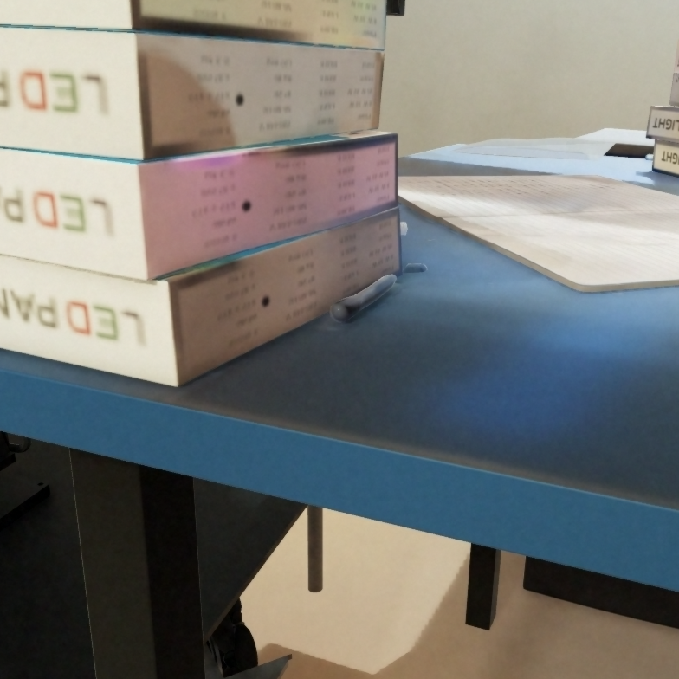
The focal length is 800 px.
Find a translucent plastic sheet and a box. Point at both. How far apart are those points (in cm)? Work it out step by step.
Translucent plastic sheet: pixel (527, 145), depth ≈ 93.6 cm
Box: pixel (270, 89), depth ≈ 29.9 cm
Gap in the image plane ≈ 21.6 cm
Depth gap = 93.6 - 29.9 = 63.7 cm
Total distance = √(gap in the image plane² + depth gap²) = √(21.6² + 63.7²) = 67.3 cm
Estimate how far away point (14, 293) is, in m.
0.280
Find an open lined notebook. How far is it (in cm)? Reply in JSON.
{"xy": [667, 237], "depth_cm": 53.6}
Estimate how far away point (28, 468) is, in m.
1.003
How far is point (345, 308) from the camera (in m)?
0.336
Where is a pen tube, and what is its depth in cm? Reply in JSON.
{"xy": [361, 298], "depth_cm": 35.1}
